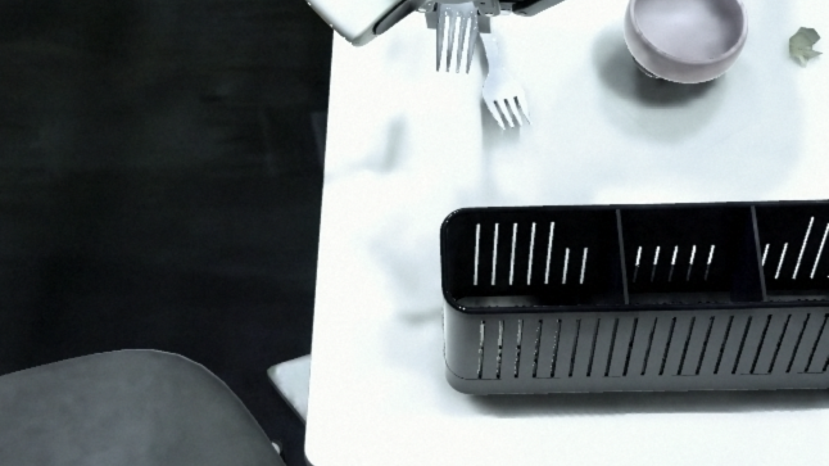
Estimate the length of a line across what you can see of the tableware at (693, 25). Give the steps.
Physical size ≈ 7.5 cm
Edge pixels: (623, 25), (748, 25)
Size in the image = 748 - 623 = 125 px
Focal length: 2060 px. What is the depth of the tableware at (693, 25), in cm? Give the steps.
Depth = focal length · physical size / size in the image = 2060 · 7.5 / 125 = 123.6 cm
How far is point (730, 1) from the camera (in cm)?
127.3
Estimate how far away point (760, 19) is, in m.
1.308
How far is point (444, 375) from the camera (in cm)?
116.8
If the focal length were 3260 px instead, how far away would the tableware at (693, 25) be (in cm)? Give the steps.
Depth = focal length · physical size / size in the image = 3260 · 7.5 / 125 = 195.6 cm
